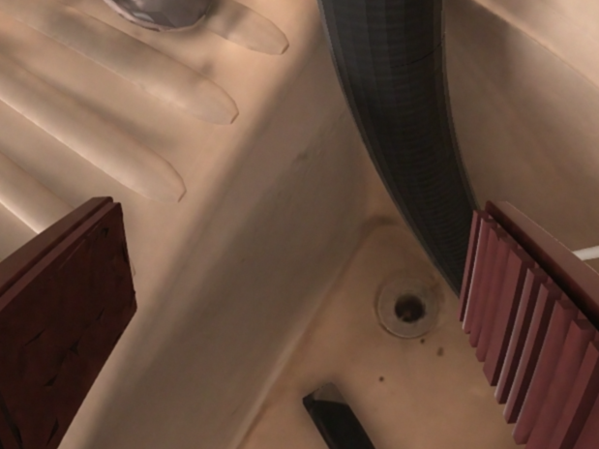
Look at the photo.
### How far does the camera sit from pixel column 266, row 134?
About 13.9 centimeters

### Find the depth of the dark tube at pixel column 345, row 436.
About 33.9 centimeters

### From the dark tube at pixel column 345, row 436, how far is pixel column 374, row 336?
About 8.6 centimeters

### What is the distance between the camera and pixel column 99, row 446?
About 12.4 centimeters

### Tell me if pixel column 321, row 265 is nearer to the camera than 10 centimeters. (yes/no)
No

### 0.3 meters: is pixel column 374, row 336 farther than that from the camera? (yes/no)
Yes

